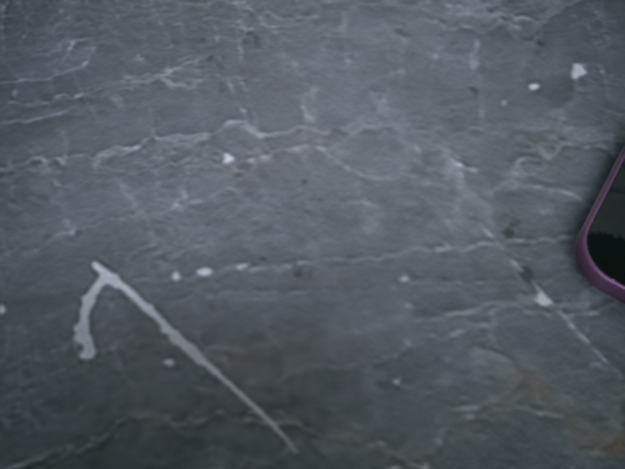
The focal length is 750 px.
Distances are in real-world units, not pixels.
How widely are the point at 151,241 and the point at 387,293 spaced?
64mm

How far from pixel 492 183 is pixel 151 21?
0.373 feet

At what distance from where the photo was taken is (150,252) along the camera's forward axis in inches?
7.75

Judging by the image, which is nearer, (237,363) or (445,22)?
(237,363)

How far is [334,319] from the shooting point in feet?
0.632

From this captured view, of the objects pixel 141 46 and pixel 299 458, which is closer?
pixel 299 458

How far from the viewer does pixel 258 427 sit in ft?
0.590

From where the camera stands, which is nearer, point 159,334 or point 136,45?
point 159,334

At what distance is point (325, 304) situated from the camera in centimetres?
19.4

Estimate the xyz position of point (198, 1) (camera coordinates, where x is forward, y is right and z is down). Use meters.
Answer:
(0.233, -0.036, -0.073)

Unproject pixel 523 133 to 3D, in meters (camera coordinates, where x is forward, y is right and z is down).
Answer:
(0.221, 0.063, -0.030)

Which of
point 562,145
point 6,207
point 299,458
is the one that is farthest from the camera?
point 562,145

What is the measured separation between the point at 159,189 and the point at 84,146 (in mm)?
25

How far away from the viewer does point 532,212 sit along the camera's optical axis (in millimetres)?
210

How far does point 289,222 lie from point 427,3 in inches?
3.56

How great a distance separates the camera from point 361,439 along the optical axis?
18.0 centimetres

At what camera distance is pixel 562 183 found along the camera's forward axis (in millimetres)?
215

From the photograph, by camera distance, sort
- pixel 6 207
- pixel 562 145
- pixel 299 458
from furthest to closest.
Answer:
1. pixel 562 145
2. pixel 6 207
3. pixel 299 458

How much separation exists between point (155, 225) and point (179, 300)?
0.023 meters

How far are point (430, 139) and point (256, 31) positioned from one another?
6.3cm

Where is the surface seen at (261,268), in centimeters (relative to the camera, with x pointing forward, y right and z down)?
(19.7, -1.4, 0.9)

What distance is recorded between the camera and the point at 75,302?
0.622ft

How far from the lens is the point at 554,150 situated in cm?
21.9
